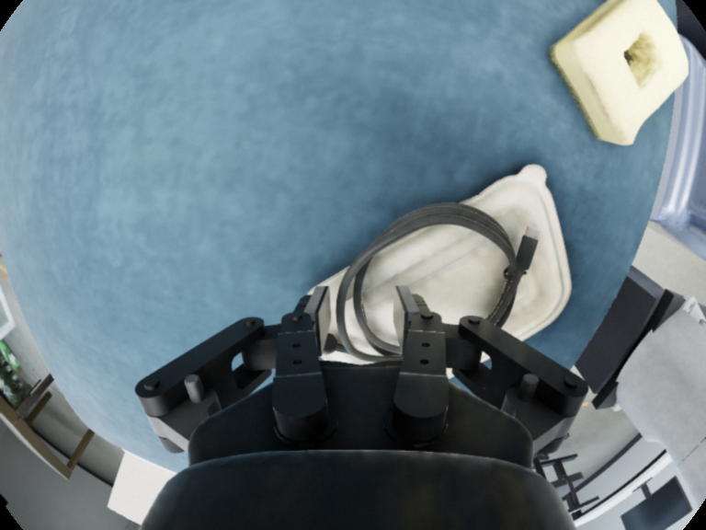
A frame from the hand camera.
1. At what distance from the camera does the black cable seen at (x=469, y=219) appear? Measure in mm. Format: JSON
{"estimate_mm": 139}
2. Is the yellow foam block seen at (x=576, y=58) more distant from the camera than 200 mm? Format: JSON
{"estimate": false}
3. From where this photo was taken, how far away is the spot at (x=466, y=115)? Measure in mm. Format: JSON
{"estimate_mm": 137}
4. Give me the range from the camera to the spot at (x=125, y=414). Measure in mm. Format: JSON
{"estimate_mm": 290}
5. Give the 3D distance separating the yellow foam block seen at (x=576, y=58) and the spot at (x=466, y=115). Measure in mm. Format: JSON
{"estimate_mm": 76}
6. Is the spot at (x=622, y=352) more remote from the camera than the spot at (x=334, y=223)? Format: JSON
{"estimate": true}
